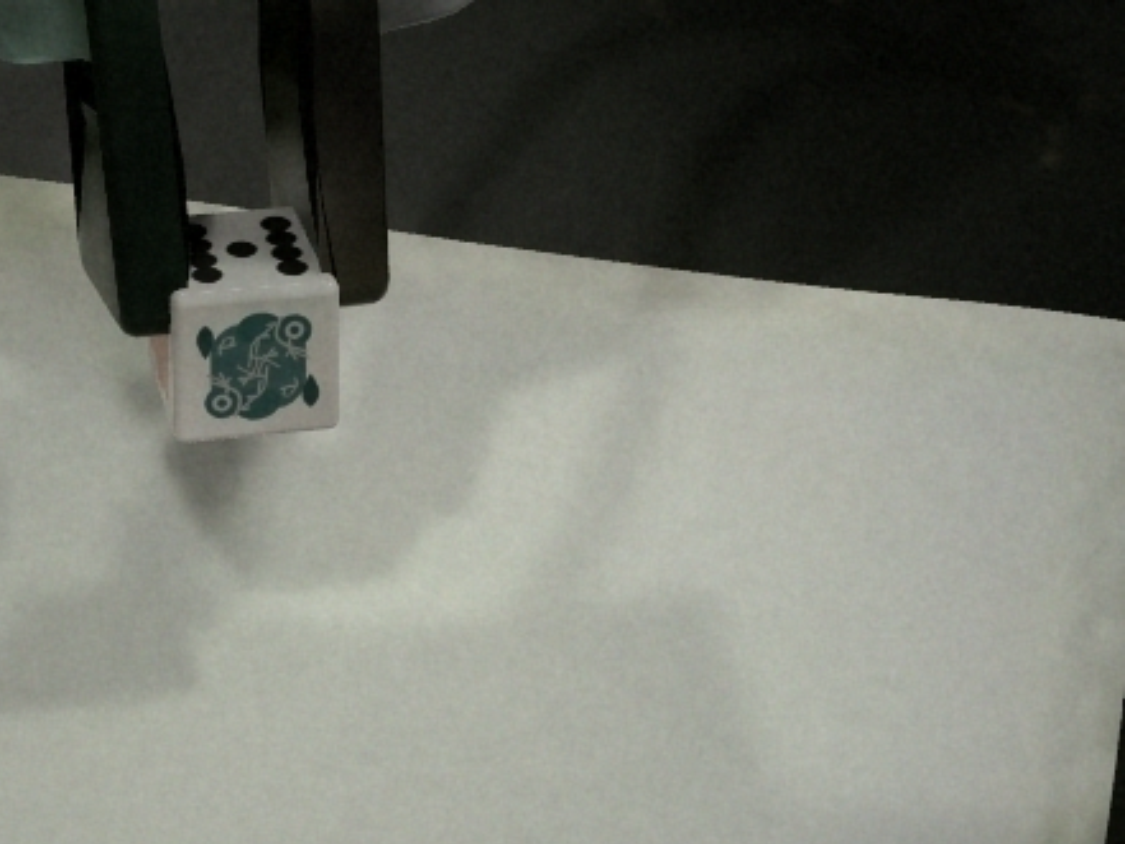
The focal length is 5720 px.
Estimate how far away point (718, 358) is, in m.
0.584
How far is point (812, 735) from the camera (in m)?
0.538
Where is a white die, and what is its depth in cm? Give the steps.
Pixel: (274, 350)
Endpoints: (243, 212), (243, 436)
Span in the image = 436 − 212 = 224 px
True span ≈ 2.1 cm
Depth = focal length × true span ÷ span in the image = 5720 × 2.1 ÷ 224 = 53.6 cm
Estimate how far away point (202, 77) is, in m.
0.626
